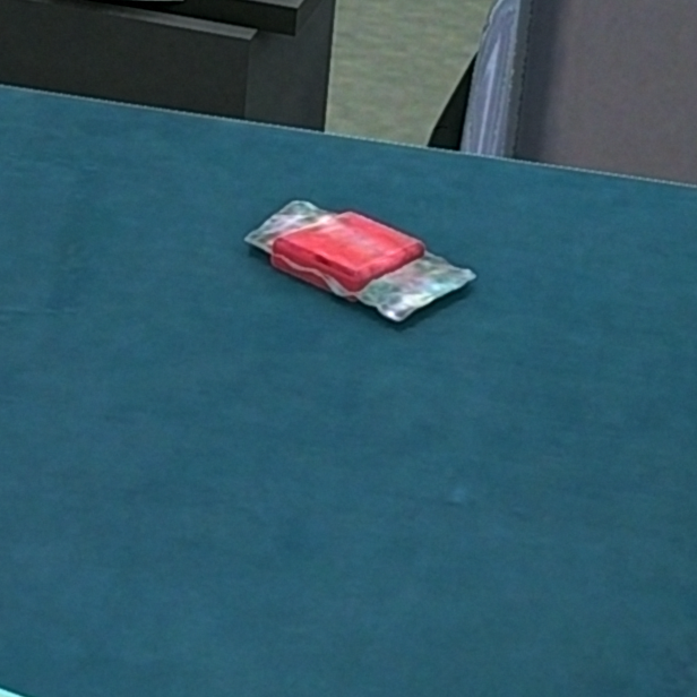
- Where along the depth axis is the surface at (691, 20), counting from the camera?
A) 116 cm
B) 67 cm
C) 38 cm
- A) 116 cm
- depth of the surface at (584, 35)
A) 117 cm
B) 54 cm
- A) 117 cm
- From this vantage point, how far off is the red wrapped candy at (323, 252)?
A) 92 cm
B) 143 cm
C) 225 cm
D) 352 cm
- A) 92 cm
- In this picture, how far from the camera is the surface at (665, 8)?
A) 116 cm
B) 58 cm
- A) 116 cm
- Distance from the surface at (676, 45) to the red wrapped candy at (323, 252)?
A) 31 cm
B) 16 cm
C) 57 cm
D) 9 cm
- A) 31 cm
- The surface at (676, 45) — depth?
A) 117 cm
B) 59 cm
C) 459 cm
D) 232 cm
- A) 117 cm
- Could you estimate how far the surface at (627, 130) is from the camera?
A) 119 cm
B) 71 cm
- A) 119 cm
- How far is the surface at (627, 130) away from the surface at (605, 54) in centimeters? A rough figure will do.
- 3 cm
